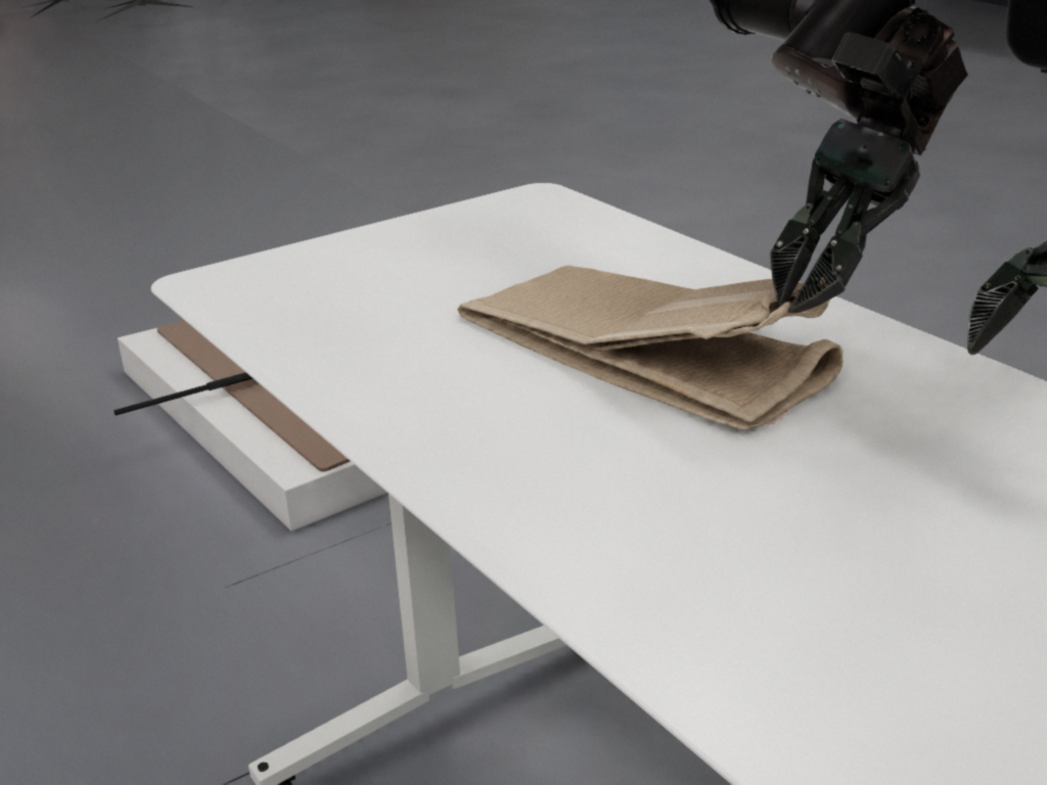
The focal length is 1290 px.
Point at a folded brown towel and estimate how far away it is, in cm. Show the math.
Position in the image: (734, 369)
Endpoints: (503, 337), (843, 361)
Span in pixels = √((843 - 503)² + (361 - 337)²) = 341 px
Real span ≈ 35.2 cm
Depth = focal length · real span / span in pixels = 1290 · 35.2 / 341 = 133.2 cm
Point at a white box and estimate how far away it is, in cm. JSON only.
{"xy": [228, 424], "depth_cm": 267.9}
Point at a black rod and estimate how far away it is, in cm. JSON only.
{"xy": [129, 408], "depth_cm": 270.1}
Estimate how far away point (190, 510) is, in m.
2.571
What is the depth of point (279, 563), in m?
2.394
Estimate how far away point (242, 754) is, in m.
1.954
